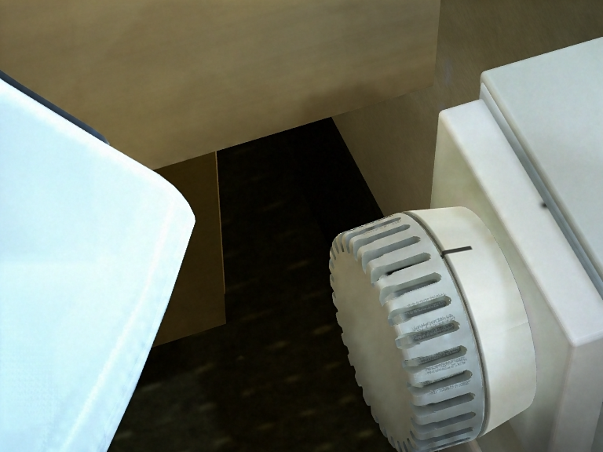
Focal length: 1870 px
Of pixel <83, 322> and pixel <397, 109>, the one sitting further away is pixel <397, 109>.
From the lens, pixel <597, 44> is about 0.476 meters away.
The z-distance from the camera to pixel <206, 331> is 1.139 meters.
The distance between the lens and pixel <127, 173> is 0.196 meters.
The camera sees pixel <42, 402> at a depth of 0.193 meters.
